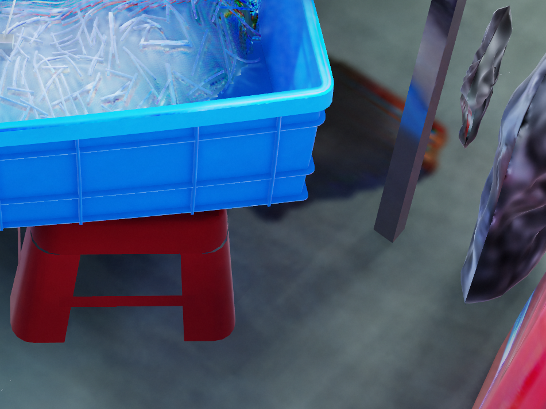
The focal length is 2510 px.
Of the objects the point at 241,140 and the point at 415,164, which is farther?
the point at 415,164

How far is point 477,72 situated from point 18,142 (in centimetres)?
61.3

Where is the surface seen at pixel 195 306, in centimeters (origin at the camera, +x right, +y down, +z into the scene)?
(-11.5, 15.2, 372.8)

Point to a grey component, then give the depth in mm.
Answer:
(5, 43), 3547 mm

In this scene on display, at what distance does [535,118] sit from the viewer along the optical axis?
334.3cm

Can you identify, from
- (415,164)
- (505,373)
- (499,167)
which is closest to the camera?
(505,373)

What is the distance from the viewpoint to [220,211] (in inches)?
141.59

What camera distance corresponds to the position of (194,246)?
3.620 metres

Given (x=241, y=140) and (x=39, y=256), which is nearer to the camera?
(x=241, y=140)

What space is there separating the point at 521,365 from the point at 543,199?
1.364 ft

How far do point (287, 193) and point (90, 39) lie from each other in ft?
1.221

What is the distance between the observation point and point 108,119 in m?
3.281

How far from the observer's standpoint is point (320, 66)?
10.999 feet

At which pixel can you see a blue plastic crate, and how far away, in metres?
(89, 166), 3.367 metres

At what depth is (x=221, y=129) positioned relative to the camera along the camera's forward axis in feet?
11.002

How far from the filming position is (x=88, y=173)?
3.379 m

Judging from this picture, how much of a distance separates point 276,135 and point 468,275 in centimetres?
54.9

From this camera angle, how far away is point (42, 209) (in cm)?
342.6

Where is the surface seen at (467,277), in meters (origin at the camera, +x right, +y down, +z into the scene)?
(0.295, 0.110, 3.801)
